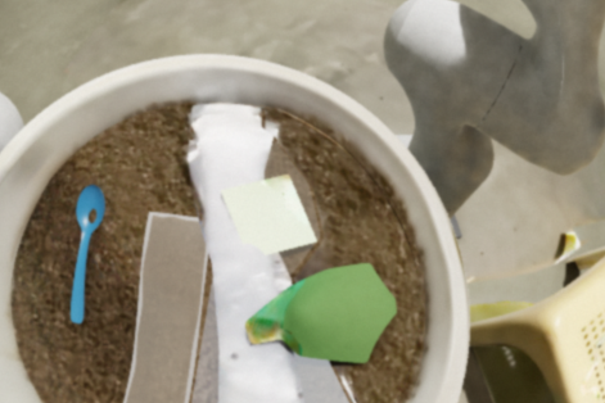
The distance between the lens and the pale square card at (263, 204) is 9.4 in.
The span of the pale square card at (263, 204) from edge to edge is 1.7 in.
